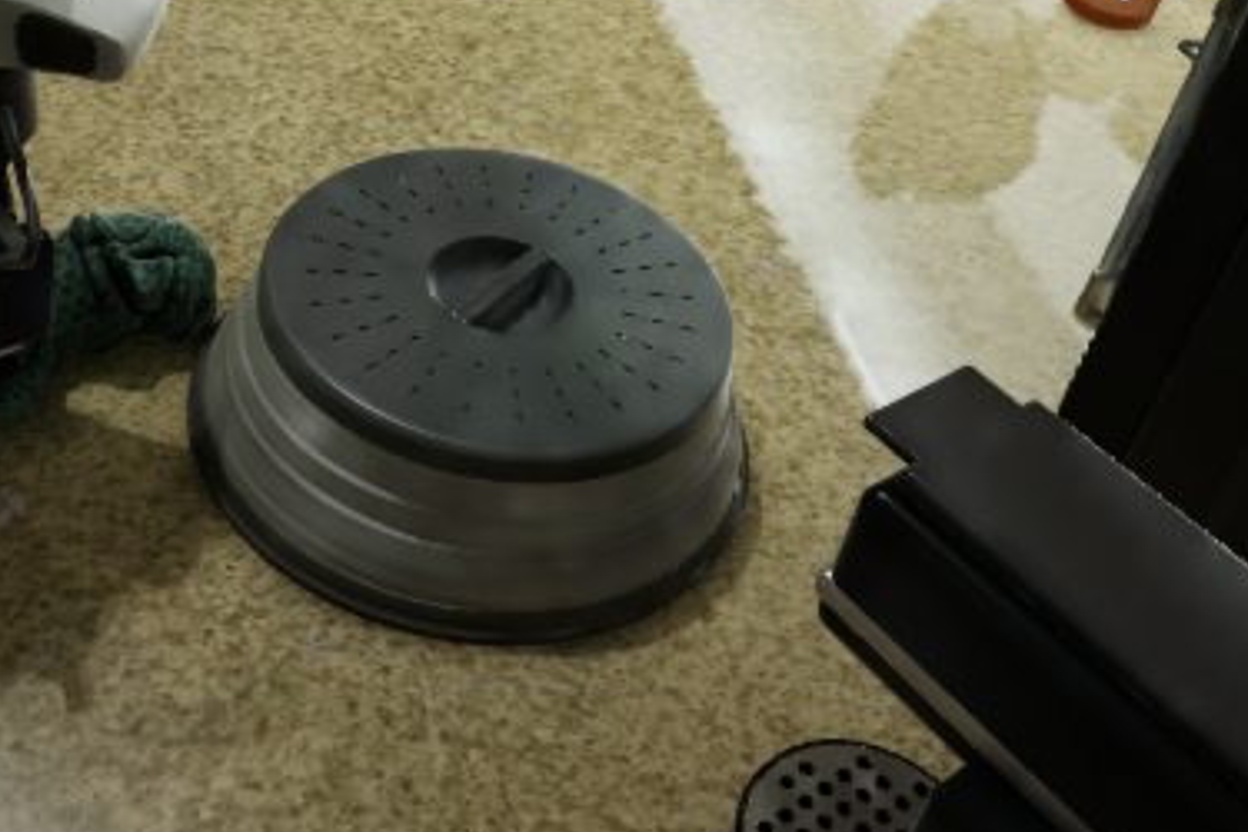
4.3 inches of clearance, enough for the gray collapsible microwave cover near (524, 411)? Reply YES or NO. -> NO
How much distance separates the camera from the gray collapsible microwave cover near (524, 411) (inches)? -> 27.5
